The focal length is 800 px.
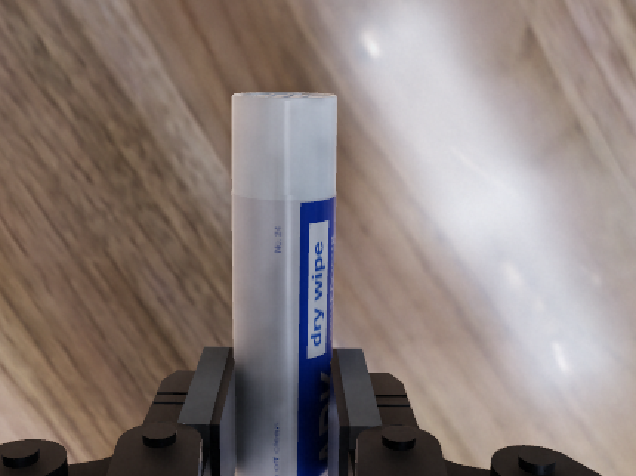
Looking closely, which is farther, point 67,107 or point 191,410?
point 67,107

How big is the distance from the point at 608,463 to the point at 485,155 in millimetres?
92

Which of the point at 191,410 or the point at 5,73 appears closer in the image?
the point at 191,410

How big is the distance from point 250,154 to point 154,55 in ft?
0.227

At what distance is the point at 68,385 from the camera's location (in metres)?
0.211

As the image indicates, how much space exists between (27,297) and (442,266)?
0.353 ft

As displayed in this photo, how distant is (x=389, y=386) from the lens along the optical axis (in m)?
0.146

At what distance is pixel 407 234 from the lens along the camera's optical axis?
20.0 centimetres

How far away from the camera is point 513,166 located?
196mm

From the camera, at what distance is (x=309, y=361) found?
0.463ft

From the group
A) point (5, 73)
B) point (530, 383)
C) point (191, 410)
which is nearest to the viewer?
point (191, 410)

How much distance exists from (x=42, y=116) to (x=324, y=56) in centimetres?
7.0

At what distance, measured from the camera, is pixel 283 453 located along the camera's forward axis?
144 mm

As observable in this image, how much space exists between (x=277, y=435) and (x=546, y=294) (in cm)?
9.2

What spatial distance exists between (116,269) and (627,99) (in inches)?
5.19

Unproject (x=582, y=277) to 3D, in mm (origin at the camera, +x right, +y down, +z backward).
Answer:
(67, 10, -203)

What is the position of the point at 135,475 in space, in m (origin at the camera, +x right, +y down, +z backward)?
(-0.024, 0.031, -0.103)

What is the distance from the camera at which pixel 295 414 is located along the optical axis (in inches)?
5.60

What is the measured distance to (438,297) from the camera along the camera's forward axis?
20.5 cm

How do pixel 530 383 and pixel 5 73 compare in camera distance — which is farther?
pixel 530 383

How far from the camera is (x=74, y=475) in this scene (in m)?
0.112

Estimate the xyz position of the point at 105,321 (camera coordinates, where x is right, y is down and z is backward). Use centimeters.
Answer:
(-5.6, 2.2, -20.7)

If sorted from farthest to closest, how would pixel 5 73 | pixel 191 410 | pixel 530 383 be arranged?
pixel 530 383 → pixel 5 73 → pixel 191 410
